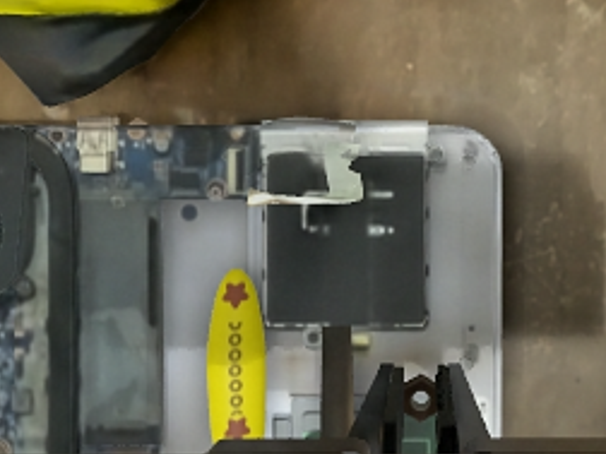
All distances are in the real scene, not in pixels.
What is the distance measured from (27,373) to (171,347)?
48 mm

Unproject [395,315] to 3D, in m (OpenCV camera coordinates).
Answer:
(0.033, 0.031, 0.218)

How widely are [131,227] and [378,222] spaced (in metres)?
0.086

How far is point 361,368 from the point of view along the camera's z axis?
22.6 cm

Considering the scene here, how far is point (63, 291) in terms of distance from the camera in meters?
0.236

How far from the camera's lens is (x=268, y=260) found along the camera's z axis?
0.226 metres

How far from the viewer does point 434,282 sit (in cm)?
21.8

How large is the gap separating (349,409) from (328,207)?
0.070 m

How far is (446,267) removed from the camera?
8.52 inches

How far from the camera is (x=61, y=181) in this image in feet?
0.762

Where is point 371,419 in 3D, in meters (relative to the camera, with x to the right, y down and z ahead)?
(0.016, 0.043, 0.144)

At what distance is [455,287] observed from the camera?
0.217 meters

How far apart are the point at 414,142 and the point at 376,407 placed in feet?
0.316

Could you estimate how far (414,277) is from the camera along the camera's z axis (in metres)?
0.216

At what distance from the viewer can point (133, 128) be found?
22.6cm

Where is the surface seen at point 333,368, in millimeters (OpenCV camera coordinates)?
(12, 49, 224)

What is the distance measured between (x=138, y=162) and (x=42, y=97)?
0.045 m

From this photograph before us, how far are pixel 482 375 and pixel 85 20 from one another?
181 millimetres
